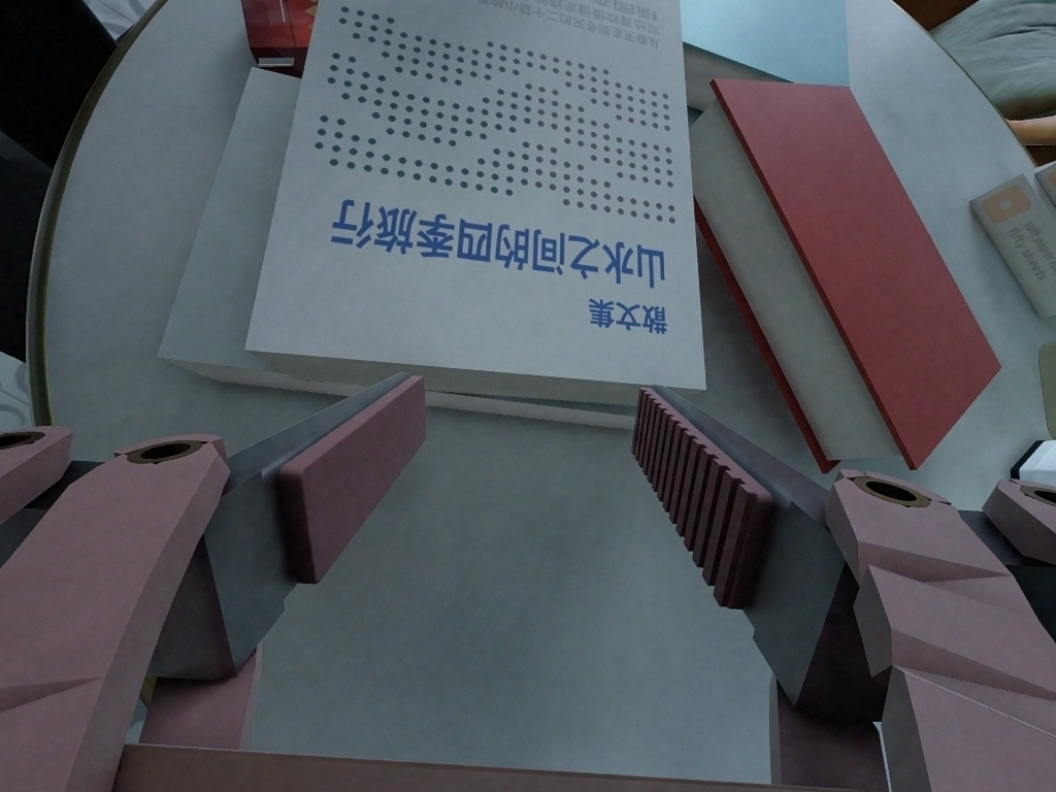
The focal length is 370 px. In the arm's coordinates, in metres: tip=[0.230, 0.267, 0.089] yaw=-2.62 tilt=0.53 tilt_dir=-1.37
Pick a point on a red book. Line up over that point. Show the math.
Red book: at (832, 339)
Going straight down, the gripper lands at: (495, 439)
Offset right in the image ≈ 0.160 m
Offset up in the image ≈ 0.057 m
Image right, in the arm's axes = (cos(yaw), sin(yaw)) = (cos(-2.62), sin(-2.62)) = (-0.867, -0.498)
Image up, in the arm's axes = (-sin(yaw), cos(yaw)) = (0.498, -0.867)
Move = offset right × image right + offset up × image up = 0.160 × (-0.867, -0.498) + 0.057 × (0.498, -0.867) = (-0.110, -0.129) m
Goal = tip + move = (0.230, 0.267) + (-0.110, -0.129) = (0.120, 0.138) m
Distance to move = √((-0.110)² + (-0.129)²) = 0.170 m
Already lined up (within 0.02 m)? 0.170 ≥ 0.02, so no
